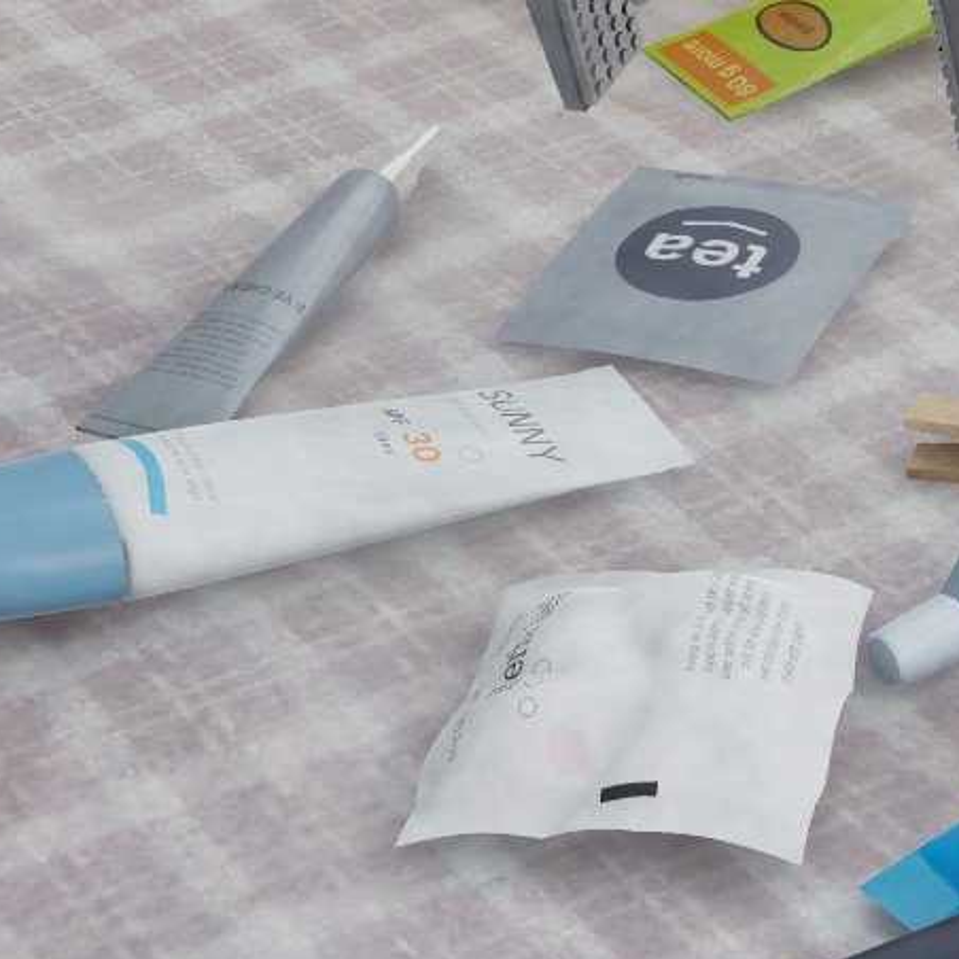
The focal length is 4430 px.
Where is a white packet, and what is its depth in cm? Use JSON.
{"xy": [735, 741], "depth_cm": 76.3}
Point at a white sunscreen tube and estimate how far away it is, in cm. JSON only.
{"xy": [202, 474], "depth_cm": 84.2}
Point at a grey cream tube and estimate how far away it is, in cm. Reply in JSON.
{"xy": [259, 308], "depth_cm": 92.0}
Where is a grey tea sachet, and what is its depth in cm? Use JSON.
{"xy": [663, 291], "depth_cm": 91.9}
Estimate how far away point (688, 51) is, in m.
1.021
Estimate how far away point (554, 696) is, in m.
0.766
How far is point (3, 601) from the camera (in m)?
0.825
